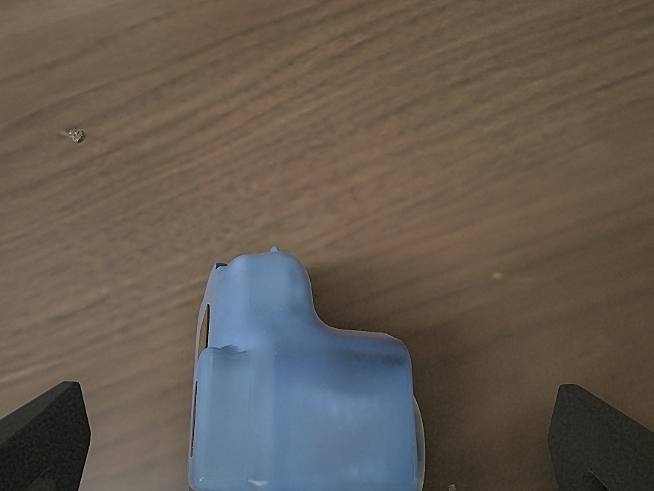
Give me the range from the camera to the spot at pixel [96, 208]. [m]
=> Approximately 0.178 m.
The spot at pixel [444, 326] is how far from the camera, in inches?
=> Approximately 6.7 in.
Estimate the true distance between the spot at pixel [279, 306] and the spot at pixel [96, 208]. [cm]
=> Approximately 8.9 cm.
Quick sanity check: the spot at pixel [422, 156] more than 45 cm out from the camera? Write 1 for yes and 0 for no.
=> 0
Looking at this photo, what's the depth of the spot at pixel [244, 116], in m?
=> Approximately 0.189 m.
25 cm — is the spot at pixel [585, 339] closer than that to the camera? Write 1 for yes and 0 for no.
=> 1
